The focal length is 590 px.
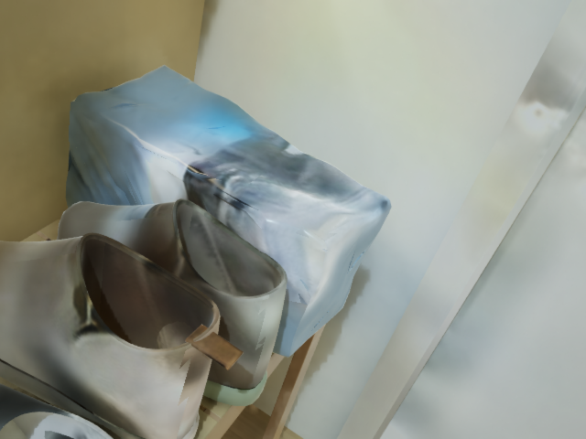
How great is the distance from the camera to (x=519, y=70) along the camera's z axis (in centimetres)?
55.0

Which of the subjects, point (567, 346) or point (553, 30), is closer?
point (553, 30)

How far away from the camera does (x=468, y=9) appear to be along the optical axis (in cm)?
54.7

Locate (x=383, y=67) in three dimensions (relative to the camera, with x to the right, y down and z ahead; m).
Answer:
(0.094, -0.158, 0.614)

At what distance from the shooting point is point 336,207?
0.485m

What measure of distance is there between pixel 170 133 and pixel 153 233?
0.329 feet

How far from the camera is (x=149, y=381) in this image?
1.263 ft

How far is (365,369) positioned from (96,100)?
1.740ft

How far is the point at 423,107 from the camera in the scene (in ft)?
2.012

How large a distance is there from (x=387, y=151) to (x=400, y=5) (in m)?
0.156

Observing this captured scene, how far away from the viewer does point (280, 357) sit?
0.589 metres

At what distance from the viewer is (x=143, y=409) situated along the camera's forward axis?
1.330ft

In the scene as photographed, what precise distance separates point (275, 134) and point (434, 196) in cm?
20.9

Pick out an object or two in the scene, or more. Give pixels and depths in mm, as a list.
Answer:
- shoe (162,337): 460 mm

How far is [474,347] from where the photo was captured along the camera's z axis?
71.4 cm

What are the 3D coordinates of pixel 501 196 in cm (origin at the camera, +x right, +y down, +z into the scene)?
(21.3, -2.4, 60.8)

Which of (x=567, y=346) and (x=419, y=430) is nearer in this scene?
(x=567, y=346)

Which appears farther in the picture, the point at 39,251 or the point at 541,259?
the point at 541,259
